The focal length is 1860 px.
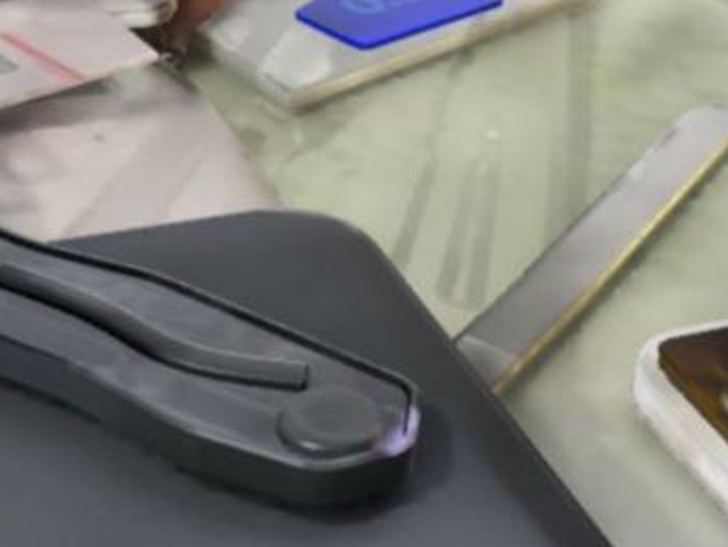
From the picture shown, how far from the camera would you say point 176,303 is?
0.178m

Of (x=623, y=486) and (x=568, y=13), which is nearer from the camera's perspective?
(x=623, y=486)

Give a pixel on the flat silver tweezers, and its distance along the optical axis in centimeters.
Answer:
(575, 284), 25.2 centimeters

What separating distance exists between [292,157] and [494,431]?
0.120m

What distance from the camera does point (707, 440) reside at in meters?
0.219

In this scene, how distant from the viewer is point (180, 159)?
0.884ft

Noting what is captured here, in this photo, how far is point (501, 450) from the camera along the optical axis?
0.559 feet

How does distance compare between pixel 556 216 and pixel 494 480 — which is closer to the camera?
pixel 494 480

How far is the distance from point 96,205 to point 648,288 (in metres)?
0.077

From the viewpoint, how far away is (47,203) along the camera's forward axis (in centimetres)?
25.1

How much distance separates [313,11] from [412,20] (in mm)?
17

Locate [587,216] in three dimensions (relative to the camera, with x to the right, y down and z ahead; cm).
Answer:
(3.2, -0.8, 26.7)

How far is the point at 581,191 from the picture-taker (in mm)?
282

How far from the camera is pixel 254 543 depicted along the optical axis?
0.157 metres

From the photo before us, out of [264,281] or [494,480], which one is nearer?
[494,480]

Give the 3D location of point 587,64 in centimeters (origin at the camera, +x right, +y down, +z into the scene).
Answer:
(3.8, -3.6, 32.0)

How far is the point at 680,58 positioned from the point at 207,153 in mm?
95

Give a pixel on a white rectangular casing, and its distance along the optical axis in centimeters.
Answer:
(722,415), 22.3 centimeters

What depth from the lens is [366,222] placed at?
0.270 m
